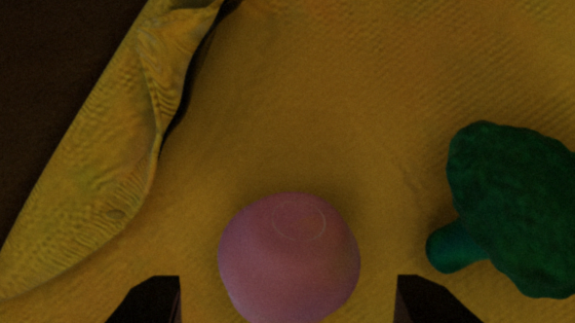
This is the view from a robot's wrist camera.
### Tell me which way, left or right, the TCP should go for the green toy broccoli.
Right.

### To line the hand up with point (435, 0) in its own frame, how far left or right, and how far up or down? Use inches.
Right by 2 inches, up by 3 inches.

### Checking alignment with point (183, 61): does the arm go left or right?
Left.

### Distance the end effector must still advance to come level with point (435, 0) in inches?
Approx. 2 inches.

